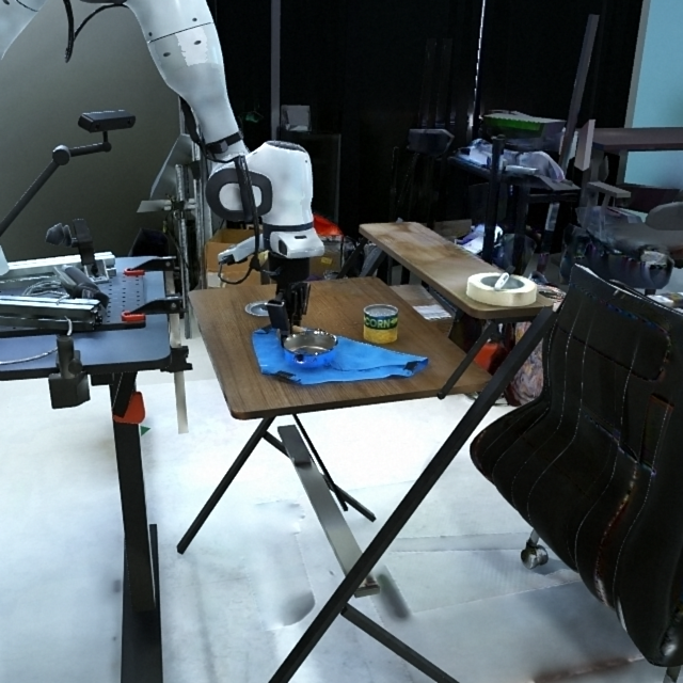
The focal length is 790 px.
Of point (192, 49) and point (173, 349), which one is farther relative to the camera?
point (173, 349)

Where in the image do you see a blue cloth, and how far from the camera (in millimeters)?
[370, 367], 1360 millimeters

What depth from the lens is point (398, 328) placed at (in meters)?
1.556

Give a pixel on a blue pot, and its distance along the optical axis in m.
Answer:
(321, 346), 1.423 m

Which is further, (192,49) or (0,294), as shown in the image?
(0,294)

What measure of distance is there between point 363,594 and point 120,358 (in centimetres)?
59.0

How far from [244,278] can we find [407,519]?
485mm

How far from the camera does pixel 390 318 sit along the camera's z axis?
1.463m

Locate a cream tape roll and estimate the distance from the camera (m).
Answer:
(477, 283), 1.320 m

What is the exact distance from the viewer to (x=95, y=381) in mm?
1269

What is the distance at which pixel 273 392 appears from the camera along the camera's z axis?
4.188 ft

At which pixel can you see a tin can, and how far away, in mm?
(385, 331), 1469 mm

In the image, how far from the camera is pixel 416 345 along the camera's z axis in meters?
1.473

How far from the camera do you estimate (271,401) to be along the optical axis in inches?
48.96

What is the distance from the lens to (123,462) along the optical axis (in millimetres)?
1567

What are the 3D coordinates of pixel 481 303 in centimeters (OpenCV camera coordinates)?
(23.0, -6.2, 130.1)

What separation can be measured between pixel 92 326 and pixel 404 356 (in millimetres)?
532

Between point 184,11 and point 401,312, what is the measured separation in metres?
0.725

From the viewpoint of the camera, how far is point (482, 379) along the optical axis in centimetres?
133.3

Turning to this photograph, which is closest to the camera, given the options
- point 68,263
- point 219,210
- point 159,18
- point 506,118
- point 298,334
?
point 159,18

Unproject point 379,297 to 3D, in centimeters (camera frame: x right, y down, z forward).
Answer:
(8.3, -9.7, 173.5)
